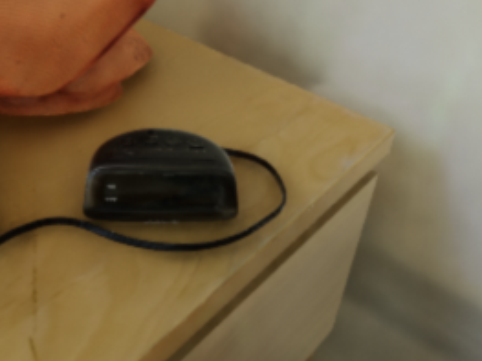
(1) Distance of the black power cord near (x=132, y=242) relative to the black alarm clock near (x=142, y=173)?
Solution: Close to 4 centimeters.
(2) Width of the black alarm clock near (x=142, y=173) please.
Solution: 6 centimeters
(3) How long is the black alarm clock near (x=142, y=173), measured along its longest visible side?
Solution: Around 9 centimeters long.
